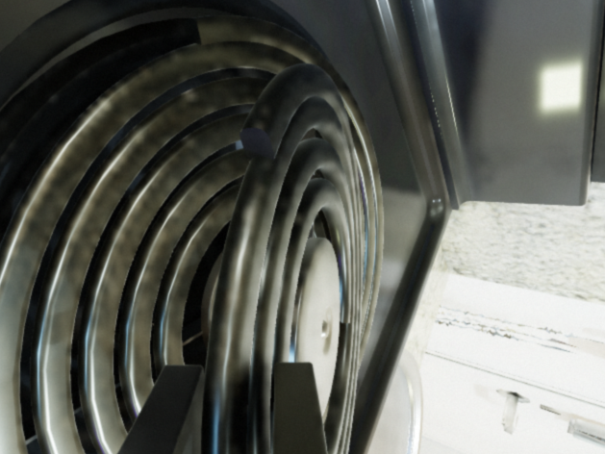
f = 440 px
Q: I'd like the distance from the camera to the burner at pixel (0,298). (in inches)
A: 3.4in
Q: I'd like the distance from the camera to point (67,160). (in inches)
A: 3.7in
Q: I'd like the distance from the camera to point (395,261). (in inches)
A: 11.8in
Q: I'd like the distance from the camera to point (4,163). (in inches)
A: 4.0in
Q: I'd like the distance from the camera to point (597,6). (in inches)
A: 8.2in
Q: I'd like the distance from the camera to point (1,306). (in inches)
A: 3.4in
